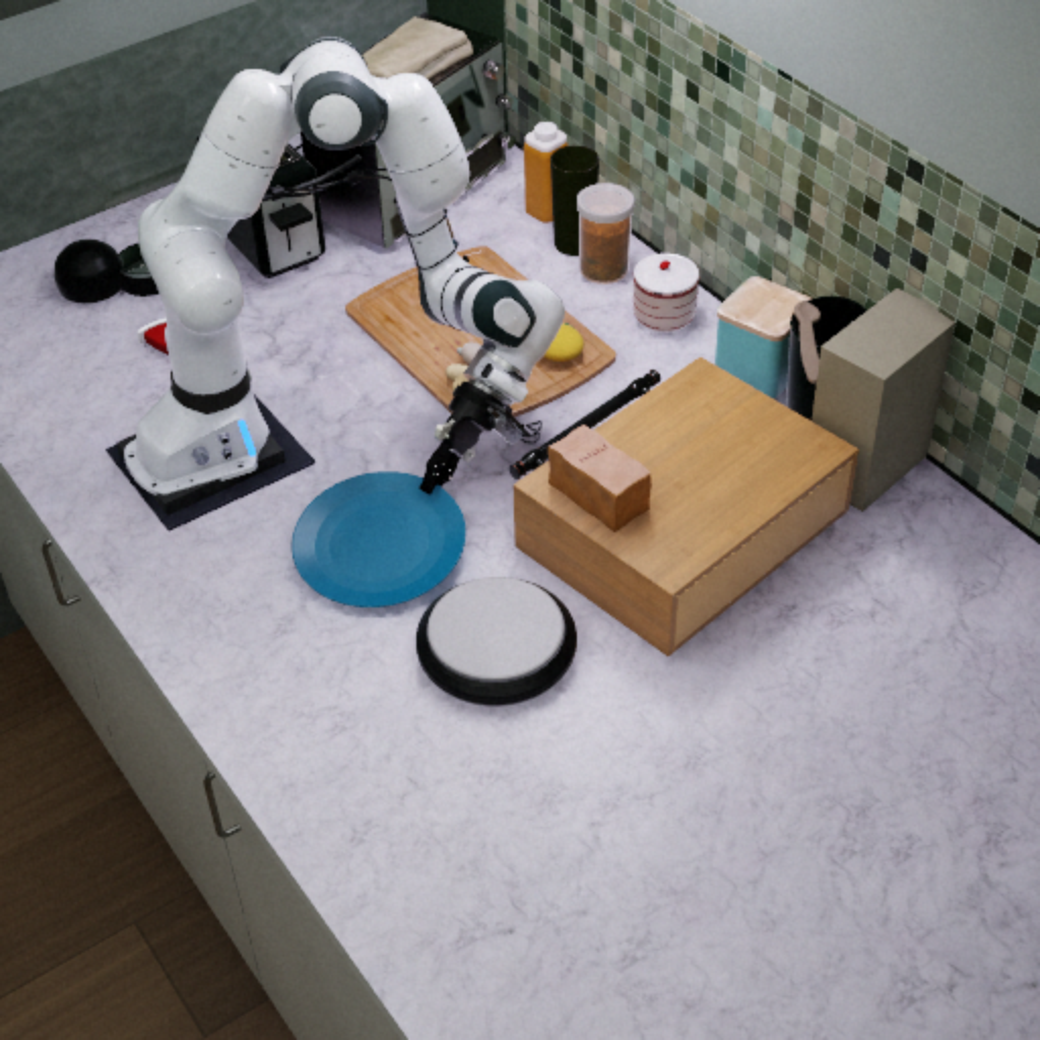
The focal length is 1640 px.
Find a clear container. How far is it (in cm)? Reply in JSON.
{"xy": [606, 238], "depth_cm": 281.1}
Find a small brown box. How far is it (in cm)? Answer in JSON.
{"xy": [594, 488], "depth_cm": 225.3}
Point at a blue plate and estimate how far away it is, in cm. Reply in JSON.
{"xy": [401, 543], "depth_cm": 242.1}
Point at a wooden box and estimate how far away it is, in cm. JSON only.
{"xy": [709, 494], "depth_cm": 232.0}
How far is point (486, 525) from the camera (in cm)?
246.6
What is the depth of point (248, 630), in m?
2.325
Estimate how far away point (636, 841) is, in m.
2.062
